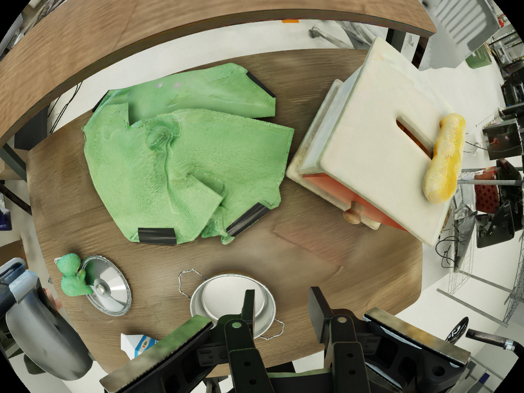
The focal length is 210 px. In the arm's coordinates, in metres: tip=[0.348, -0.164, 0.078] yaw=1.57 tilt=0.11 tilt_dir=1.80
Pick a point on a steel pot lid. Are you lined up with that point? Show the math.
Steel pot lid: at (107, 275)
Where the gripper would land: (263, 252)
Offset right in the picture ~ -0.215 m
Offset up in the picture ~ -0.039 m
Picture right, in the arm's axes = (cos(yaw), sin(yaw)) = (cos(1.57), sin(1.57)) = (0.001, 1.000)
Picture up, in the arm's axes = (-sin(yaw), cos(yaw)) = (-1.000, 0.001)
Move = offset right * picture right + offset up * picture up = -0.215 * (0.001, 1.000) + (-0.039) * (-1.000, 0.001) = (0.039, -0.215) m
New position = tip + move = (0.348, -0.164) + (0.039, -0.215) = (0.387, -0.379) m
Length of the move = sqrt(0.039**2 + (-0.215)**2) = 0.219 m
Lined up (within 0.02 m)? 0.219 >= 0.02, so no
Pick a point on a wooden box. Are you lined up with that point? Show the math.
Wooden box: at (351, 138)
Where the gripper would land: (263, 252)
Offset right in the picture ~ 0.050 m
Offset up in the picture ~ 0.113 m
Picture right, in the arm's axes = (cos(yaw), sin(yaw)) = (cos(1.57), sin(1.57)) = (0.001, 1.000)
Picture up, in the arm's axes = (-sin(yaw), cos(yaw)) = (-1.000, 0.001)
Move = offset right * picture right + offset up * picture up = 0.050 * (0.001, 1.000) + 0.113 * (-1.000, 0.001) = (-0.113, 0.050) m
New position = tip + move = (0.348, -0.164) + (-0.113, 0.050) = (0.235, -0.114) m
Length of the move = sqrt((-0.113)**2 + 0.050**2) = 0.124 m
Lined up (within 0.02 m)? 0.124 >= 0.02, so no
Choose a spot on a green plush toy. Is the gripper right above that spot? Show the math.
Green plush toy: at (72, 281)
Where the gripper would land: (263, 252)
Offset right in the picture ~ -0.270 m
Offset up in the picture ~ -0.049 m
Picture right, in the arm's axes = (cos(yaw), sin(yaw)) = (cos(1.57), sin(1.57)) = (0.001, 1.000)
Picture up, in the arm's axes = (-sin(yaw), cos(yaw)) = (-1.000, 0.001)
Move = offset right * picture right + offset up * picture up = -0.270 * (0.001, 1.000) + (-0.049) * (-1.000, 0.001) = (0.049, -0.270) m
New position = tip + move = (0.348, -0.164) + (0.049, -0.270) = (0.397, -0.434) m
Length of the move = sqrt(0.049**2 + (-0.270)**2) = 0.274 m
Lined up (within 0.02 m)? 0.274 >= 0.02, so no
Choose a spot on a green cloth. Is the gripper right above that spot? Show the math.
Green cloth: at (141, 166)
Where the gripper would land: (263, 252)
Offset right in the picture ~ -0.140 m
Offset up in the picture ~ 0.103 m
Picture right, in the arm's axes = (cos(yaw), sin(yaw)) = (cos(1.57), sin(1.57)) = (0.001, 1.000)
Picture up, in the arm's axes = (-sin(yaw), cos(yaw)) = (-1.000, 0.001)
Move = offset right * picture right + offset up * picture up = -0.140 * (0.001, 1.000) + 0.103 * (-1.000, 0.001) = (-0.103, -0.140) m
New position = tip + move = (0.348, -0.164) + (-0.103, -0.140) = (0.245, -0.304) m
Length of the move = sqrt((-0.103)**2 + (-0.140)**2) = 0.174 m
Lined up (within 0.02 m)? 0.174 >= 0.02, so no
